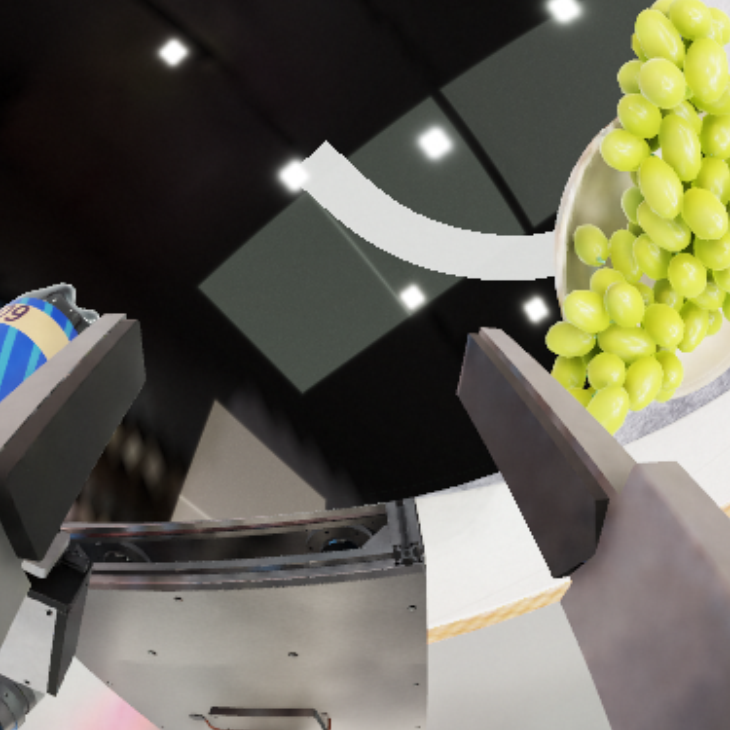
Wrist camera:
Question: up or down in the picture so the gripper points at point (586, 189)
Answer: Up

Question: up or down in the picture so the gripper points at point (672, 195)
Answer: Up

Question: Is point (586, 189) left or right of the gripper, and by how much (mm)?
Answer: Right 162 millimeters

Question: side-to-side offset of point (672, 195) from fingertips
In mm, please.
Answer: Right 155 millimeters

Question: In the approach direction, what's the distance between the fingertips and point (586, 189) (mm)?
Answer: 172 millimeters

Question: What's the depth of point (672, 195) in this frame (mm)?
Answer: 140 millimeters

